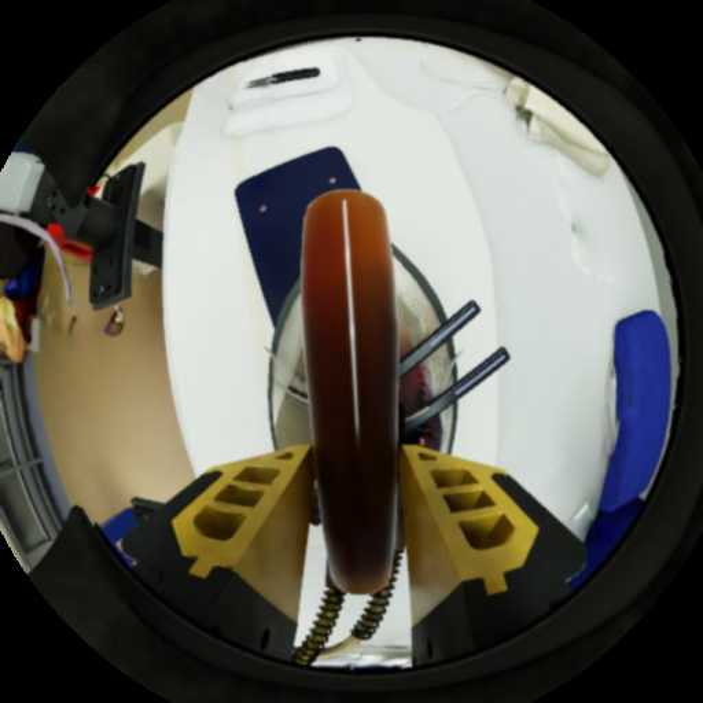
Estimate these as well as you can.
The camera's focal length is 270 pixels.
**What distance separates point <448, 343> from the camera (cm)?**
17.1 cm

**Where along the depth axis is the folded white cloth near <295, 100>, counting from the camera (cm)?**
22.0 cm

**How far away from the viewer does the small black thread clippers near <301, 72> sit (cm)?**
20.9 cm

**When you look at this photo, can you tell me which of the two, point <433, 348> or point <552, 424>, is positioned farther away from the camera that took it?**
point <552, 424>

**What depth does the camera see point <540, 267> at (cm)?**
22.6 cm

